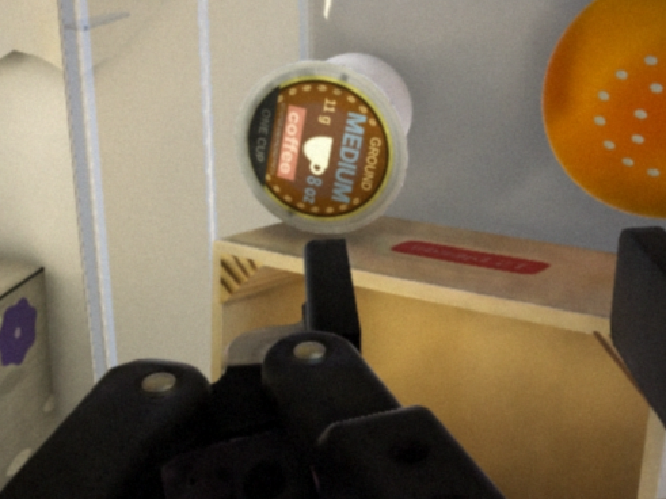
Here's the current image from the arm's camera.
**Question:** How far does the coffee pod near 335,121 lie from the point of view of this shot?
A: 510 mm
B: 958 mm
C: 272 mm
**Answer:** C

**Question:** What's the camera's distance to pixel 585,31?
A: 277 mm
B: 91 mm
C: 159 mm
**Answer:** A

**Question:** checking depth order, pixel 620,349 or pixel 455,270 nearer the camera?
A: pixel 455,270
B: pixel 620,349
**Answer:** B

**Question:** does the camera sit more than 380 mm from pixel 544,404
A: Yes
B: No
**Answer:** B

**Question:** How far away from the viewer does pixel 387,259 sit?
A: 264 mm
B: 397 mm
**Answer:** A

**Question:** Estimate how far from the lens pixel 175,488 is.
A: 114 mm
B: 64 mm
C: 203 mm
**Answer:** A

